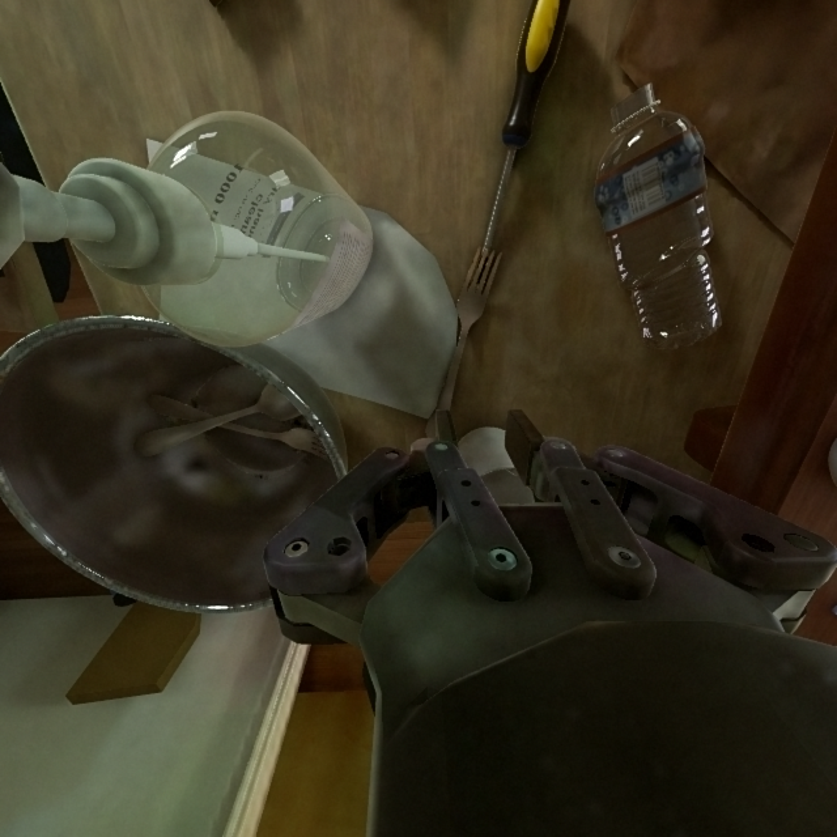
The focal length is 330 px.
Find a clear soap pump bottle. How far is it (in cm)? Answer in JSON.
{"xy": [281, 198], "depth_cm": 12.0}
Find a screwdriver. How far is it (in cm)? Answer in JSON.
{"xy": [549, 32], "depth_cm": 21.8}
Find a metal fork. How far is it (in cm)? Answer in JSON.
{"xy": [300, 434], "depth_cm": 33.6}
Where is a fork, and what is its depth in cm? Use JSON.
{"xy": [468, 310], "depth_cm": 31.4}
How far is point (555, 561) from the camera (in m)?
0.076
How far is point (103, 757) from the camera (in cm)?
116.2
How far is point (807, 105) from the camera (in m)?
0.253
